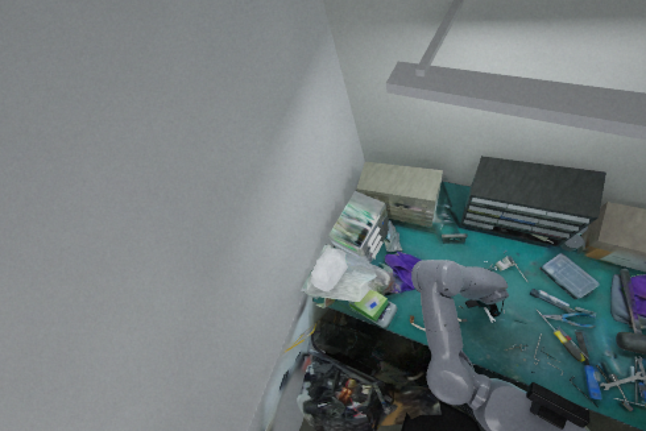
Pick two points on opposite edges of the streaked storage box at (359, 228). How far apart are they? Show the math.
Real size ≈ 25.3 cm
Endpoints: (349, 253), (373, 199)
Size in pixels = √((373 - 349)² + (253 - 199)²) = 59 px
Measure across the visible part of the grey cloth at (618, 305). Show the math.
Real size ≈ 16.1 cm
Endpoints: (611, 278), (623, 322)
Size in pixels = √((623 - 611)² + (322 - 278)²) = 46 px
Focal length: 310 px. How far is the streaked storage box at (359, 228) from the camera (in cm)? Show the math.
Distance = focal length × real size / size in pixels = 310 × 25.3 / 59 = 132.9 cm
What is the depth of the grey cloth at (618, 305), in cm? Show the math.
Distance = focal length × real size / size in pixels = 310 × 16.1 / 46 = 108.5 cm
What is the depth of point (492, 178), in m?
1.17
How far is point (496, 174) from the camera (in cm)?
116.9
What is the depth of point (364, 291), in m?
1.32
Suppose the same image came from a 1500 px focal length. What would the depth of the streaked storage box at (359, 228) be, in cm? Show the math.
Distance = focal length × real size / size in pixels = 1500 × 25.3 / 59 = 643.2 cm
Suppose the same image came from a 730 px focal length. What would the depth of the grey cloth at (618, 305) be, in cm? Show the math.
Distance = focal length × real size / size in pixels = 730 × 16.1 / 46 = 255.5 cm
